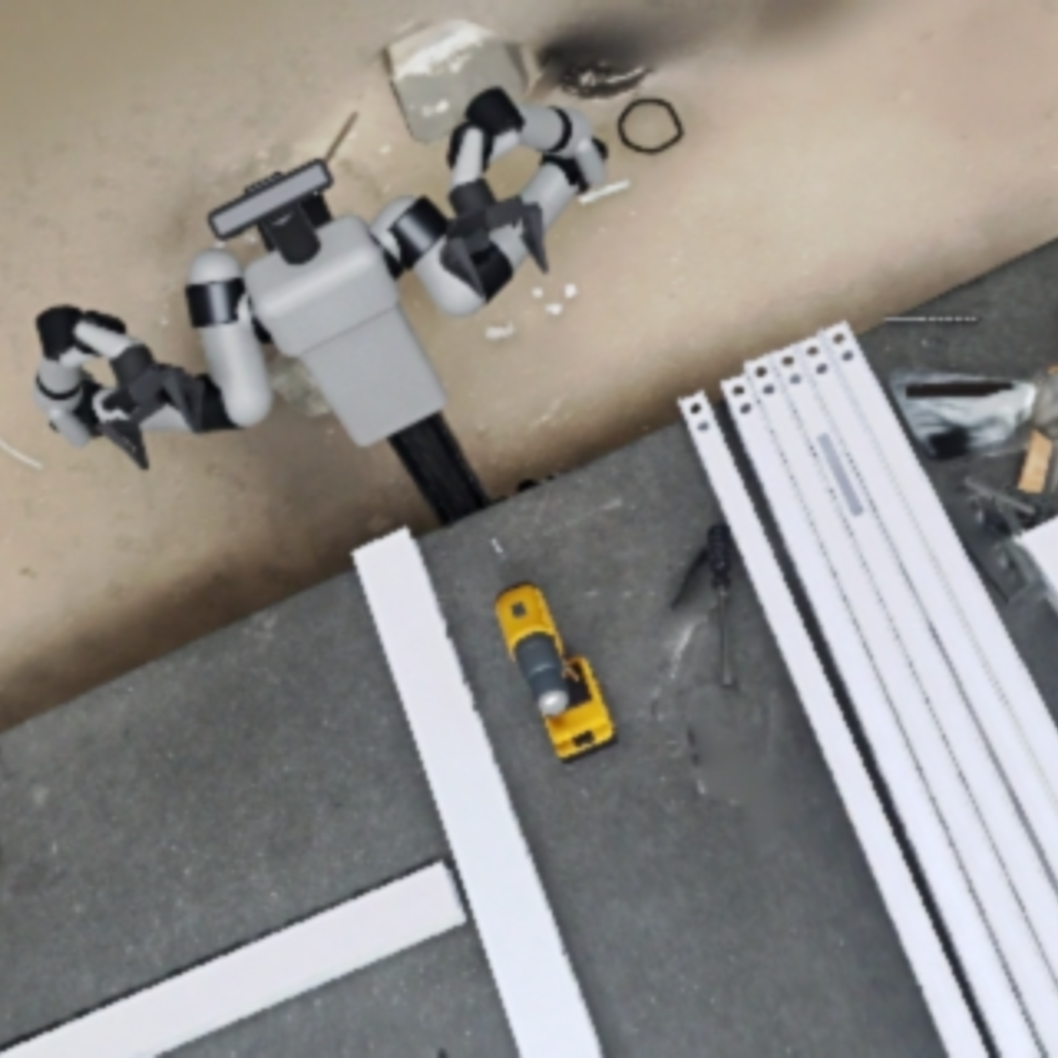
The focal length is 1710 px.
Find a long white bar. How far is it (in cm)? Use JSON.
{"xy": [533, 980], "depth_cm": 201.6}
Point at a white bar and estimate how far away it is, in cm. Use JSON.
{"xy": [368, 924], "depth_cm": 211.8}
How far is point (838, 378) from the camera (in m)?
2.277
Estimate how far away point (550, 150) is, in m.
2.403
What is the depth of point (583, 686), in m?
2.178
